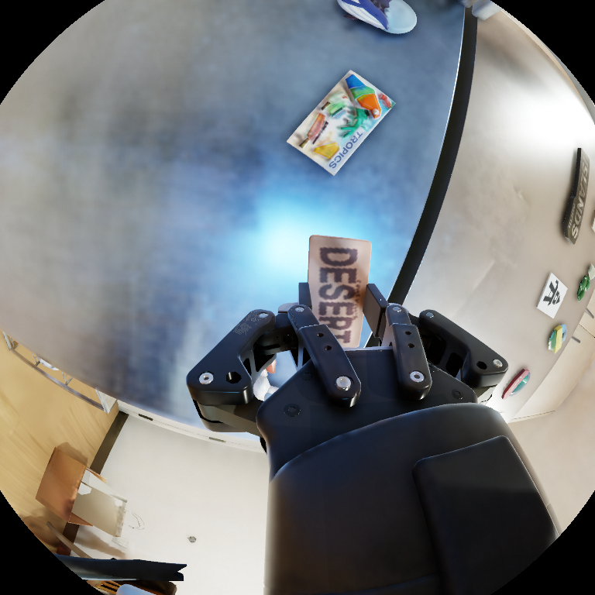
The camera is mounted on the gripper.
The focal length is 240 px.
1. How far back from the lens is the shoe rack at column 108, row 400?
From the lens, the shoe rack at column 108, row 400 is about 57.2 cm away.
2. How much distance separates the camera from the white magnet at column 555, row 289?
The distance from the camera to the white magnet at column 555, row 289 is 22.0 cm.
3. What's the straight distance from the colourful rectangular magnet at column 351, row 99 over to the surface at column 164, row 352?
The surface at column 164, row 352 lies at a distance from the colourful rectangular magnet at column 351, row 99 of about 31.6 cm.
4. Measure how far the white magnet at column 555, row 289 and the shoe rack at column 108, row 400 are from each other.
Between the white magnet at column 555, row 289 and the shoe rack at column 108, row 400, the distance is 111.3 cm.
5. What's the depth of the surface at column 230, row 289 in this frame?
The surface at column 230, row 289 appears at a camera distance of 22.1 cm.
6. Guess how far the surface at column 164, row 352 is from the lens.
The surface at column 164, row 352 is at a depth of 25.5 cm.
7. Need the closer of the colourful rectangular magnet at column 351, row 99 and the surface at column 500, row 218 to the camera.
Comparing the colourful rectangular magnet at column 351, row 99 with the surface at column 500, row 218, the nearer to the camera is the colourful rectangular magnet at column 351, row 99.
